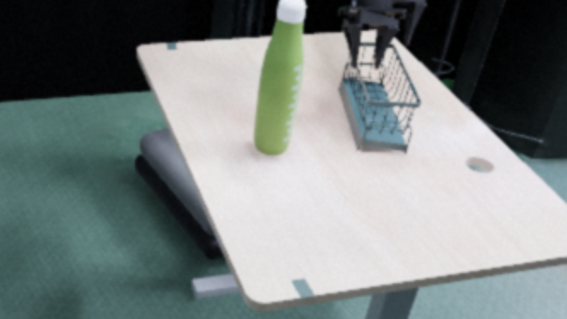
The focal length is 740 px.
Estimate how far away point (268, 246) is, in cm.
110.5
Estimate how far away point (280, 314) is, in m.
1.95
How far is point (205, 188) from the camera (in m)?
1.21
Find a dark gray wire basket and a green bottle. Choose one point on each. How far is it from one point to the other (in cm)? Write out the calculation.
Dark gray wire basket: pixel (378, 120), depth ≈ 137.2 cm
Green bottle: pixel (268, 135), depth ≈ 125.4 cm
Gap in the image plane ≈ 22.0 cm
Depth gap = 137.2 - 125.4 = 11.8 cm
Total distance = sqrt(gap in the image plane^2 + depth gap^2) = sqrt(22.0^2 + 11.8^2) = 25.0 cm
